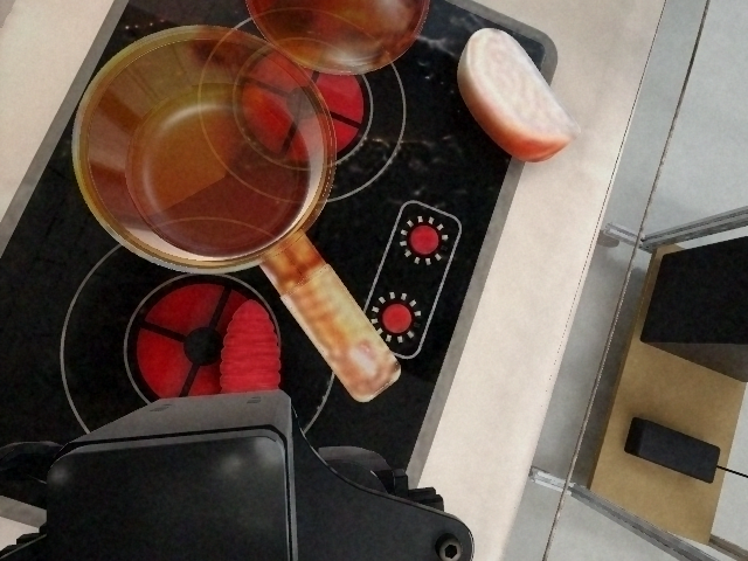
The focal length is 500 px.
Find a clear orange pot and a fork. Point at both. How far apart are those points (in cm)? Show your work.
Clear orange pot: pixel (177, 124), depth ≈ 20.8 cm
Fork: pixel (261, 351), depth ≈ 19.3 cm
Offset in the image plane ≈ 10.0 cm
Depth offset = 20.8 - 19.3 = 1.5 cm
Total distance = √(offset in the image plane² + depth offset²) = √(10.0² + 1.5²) = 10.1 cm
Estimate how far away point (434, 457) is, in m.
0.216
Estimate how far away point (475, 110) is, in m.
0.224
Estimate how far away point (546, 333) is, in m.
0.230
